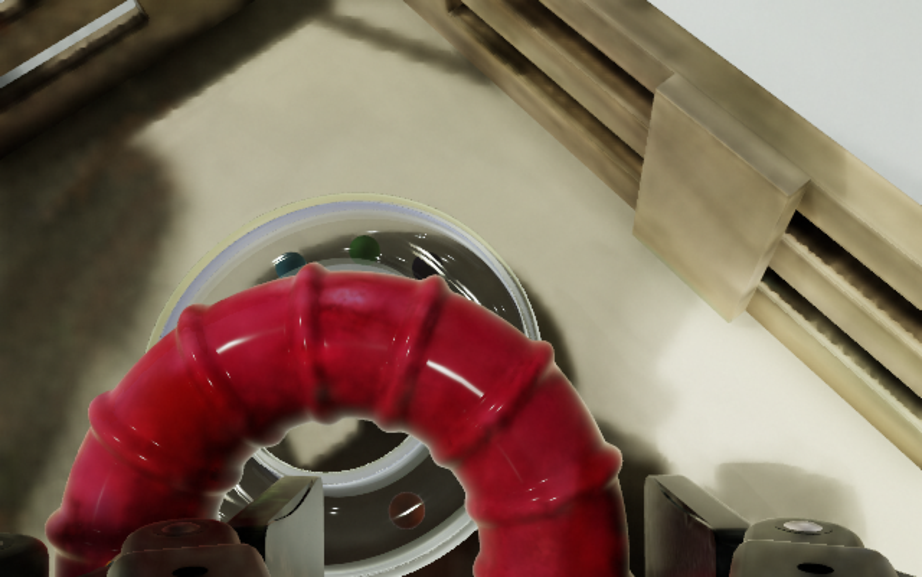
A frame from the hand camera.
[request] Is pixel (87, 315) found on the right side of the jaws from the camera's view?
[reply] no
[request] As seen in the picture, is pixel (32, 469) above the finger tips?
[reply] Yes.
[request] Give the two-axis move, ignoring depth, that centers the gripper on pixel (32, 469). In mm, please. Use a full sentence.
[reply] Centering the claw on pixel (32, 469) means moving it 97 millimetres left and 3 millimetres up.
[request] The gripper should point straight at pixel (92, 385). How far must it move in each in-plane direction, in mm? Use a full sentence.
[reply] The planar move that aligns the end effector with pixel (92, 385) is 87 millimetres left and 20 millimetres up.
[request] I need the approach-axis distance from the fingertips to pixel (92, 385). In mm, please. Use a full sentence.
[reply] In the pointing direction, the distance still to close between the jaws and pixel (92, 385) is 48 millimetres.
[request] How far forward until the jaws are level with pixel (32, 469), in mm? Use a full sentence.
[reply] For the fingertips to be even with pixel (32, 469), the arm must advance 41 millimetres.
